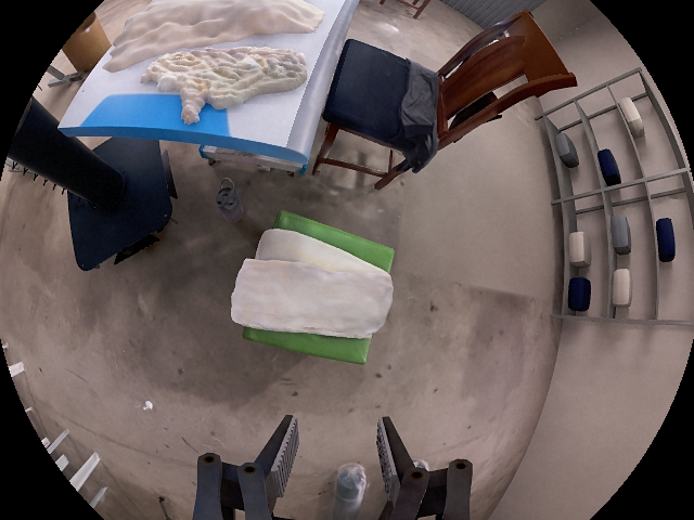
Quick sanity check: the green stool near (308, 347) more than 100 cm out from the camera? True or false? False.
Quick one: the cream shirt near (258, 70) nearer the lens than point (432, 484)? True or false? False.
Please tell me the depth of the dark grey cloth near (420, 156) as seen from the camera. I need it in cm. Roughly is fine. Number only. 76
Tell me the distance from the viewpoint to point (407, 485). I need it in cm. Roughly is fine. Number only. 6
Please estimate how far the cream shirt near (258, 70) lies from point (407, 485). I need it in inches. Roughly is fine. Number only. 19
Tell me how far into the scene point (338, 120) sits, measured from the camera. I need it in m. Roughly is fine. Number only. 0.68
